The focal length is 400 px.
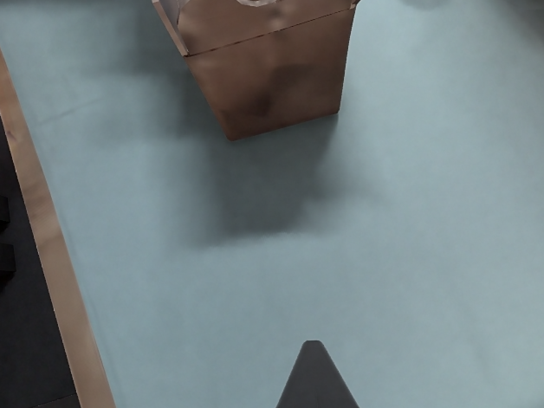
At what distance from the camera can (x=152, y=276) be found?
374 millimetres

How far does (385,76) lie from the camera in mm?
390

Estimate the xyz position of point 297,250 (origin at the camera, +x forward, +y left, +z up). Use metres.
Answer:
(0.362, -0.024, -0.043)

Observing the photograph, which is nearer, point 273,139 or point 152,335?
point 152,335

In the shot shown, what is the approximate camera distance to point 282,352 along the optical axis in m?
0.344

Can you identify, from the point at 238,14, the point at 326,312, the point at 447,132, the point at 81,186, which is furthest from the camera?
the point at 81,186

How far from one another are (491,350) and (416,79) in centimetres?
25.5

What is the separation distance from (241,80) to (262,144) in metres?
0.100

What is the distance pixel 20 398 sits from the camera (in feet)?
2.238

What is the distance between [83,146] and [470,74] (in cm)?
39.5

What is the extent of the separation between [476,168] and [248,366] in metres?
0.271

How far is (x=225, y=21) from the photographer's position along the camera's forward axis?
235 mm

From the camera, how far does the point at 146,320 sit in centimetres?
36.5

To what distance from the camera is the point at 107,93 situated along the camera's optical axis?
42.4cm

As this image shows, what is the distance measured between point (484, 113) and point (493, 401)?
25.2cm

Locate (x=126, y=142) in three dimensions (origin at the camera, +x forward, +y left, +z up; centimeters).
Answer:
(40.9, 14.8, 6.2)

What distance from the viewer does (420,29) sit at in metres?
0.397

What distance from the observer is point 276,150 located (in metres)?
0.387

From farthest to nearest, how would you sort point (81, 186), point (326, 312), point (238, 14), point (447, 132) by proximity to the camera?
point (81, 186)
point (447, 132)
point (326, 312)
point (238, 14)

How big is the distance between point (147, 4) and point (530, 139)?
0.420 m

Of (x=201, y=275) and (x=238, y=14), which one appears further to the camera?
(x=201, y=275)

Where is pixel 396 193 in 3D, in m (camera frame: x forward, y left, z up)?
(0.362, -0.115, 0.010)

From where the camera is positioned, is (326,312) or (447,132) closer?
(326,312)
